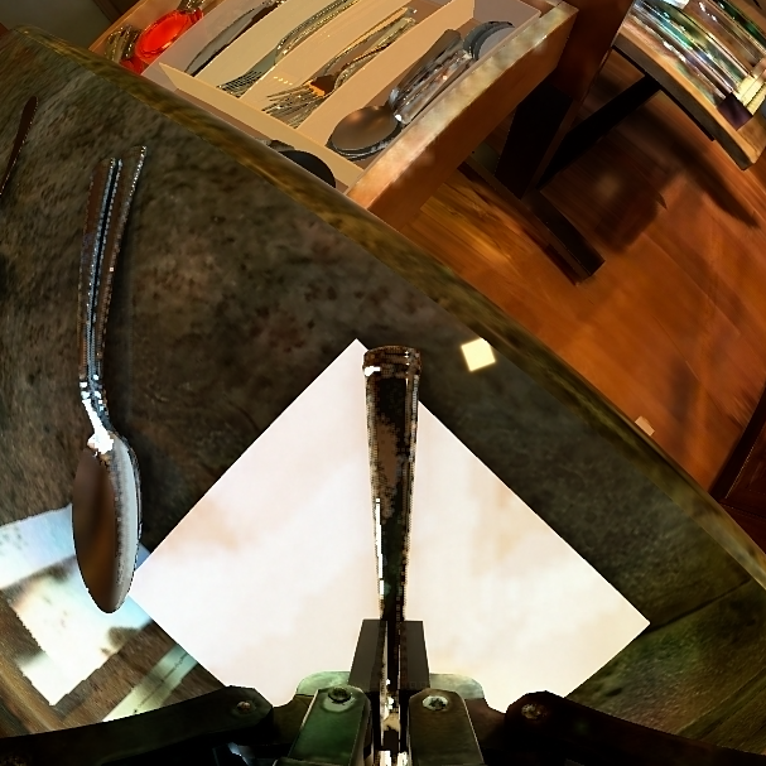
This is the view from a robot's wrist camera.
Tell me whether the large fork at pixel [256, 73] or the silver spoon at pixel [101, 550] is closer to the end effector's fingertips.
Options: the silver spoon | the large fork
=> the silver spoon
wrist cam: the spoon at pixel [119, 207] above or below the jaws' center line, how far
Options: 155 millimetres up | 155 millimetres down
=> 155 millimetres up
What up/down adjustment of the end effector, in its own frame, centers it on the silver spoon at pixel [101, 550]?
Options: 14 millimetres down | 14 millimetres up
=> 14 millimetres up
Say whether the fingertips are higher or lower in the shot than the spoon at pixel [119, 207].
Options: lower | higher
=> lower
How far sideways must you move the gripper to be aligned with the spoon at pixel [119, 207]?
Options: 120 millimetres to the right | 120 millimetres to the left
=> 120 millimetres to the left
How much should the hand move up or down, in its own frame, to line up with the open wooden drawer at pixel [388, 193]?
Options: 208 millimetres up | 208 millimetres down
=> 208 millimetres up
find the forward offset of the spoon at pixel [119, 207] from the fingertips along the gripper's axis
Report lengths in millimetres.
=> 16 millimetres
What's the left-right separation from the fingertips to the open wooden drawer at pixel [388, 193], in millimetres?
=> 7 millimetres to the left
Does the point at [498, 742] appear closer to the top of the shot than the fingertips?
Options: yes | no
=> no
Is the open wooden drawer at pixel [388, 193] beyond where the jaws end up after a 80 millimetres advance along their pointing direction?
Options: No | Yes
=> Yes
